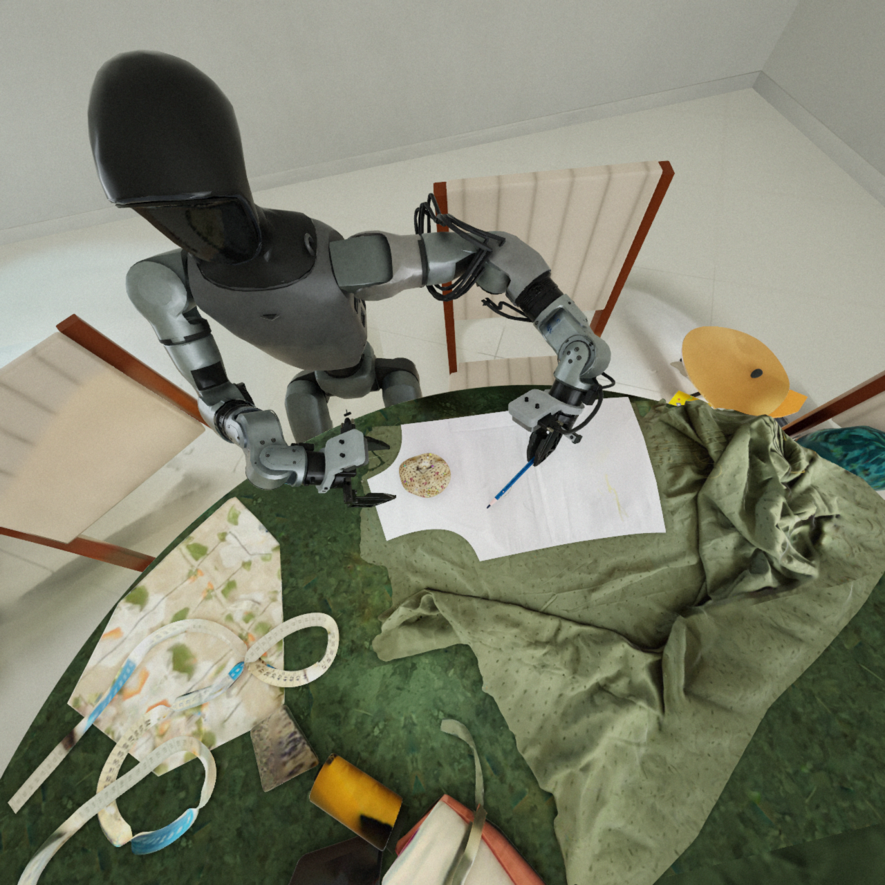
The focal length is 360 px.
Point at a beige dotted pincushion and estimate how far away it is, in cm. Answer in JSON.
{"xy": [420, 474], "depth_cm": 61.4}
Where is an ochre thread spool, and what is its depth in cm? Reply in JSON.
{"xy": [378, 812], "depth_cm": 42.9}
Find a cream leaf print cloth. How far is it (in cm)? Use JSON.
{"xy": [228, 593], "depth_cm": 58.4}
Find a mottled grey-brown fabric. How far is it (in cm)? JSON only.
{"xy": [291, 751], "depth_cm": 48.8}
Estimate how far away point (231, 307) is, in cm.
48.3
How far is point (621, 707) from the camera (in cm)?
46.0
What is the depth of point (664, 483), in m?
0.604
